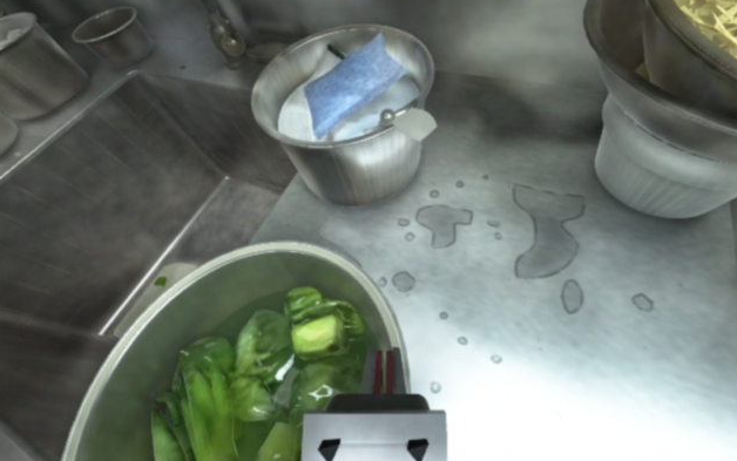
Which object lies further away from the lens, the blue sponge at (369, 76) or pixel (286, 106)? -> pixel (286, 106)
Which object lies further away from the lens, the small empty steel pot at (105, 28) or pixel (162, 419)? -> the small empty steel pot at (105, 28)
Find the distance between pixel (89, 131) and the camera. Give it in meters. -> 0.660 meters
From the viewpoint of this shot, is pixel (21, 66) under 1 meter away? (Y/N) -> Y
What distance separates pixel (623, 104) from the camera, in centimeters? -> 22.6 centimeters
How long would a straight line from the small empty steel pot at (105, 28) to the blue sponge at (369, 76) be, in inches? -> 29.6 inches
